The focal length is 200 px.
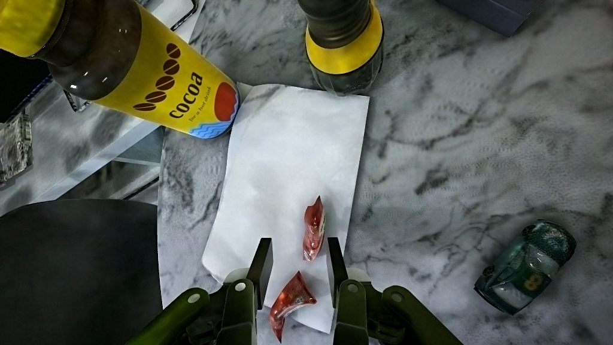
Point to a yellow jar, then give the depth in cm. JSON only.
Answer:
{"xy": [120, 37], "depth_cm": 12.6}

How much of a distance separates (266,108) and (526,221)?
0.810ft

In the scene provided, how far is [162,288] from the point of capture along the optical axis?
0.25m

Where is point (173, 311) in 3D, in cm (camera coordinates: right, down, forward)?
(-5.4, 5.7, 8.3)

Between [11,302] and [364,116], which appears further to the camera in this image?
[11,302]

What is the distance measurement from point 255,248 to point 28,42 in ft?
0.68

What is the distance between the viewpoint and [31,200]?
60.8 centimetres

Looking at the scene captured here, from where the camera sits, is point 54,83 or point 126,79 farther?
point 54,83

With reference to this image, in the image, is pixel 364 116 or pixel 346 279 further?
pixel 364 116

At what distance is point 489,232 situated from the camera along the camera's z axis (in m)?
0.16

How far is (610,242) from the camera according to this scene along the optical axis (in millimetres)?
139

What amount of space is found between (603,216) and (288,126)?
0.819 feet

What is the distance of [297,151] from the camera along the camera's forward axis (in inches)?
8.34

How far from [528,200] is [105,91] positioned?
0.31 meters

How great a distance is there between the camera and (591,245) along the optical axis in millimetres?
142

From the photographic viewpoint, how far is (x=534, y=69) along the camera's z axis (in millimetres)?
162

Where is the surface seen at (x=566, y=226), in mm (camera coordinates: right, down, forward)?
(187, 39, 147)

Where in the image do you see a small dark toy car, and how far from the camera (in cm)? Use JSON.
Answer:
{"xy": [535, 269], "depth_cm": 13.4}

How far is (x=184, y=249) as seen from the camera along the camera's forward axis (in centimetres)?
24.9

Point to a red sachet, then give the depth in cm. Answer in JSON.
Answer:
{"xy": [318, 214], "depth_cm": 18.0}
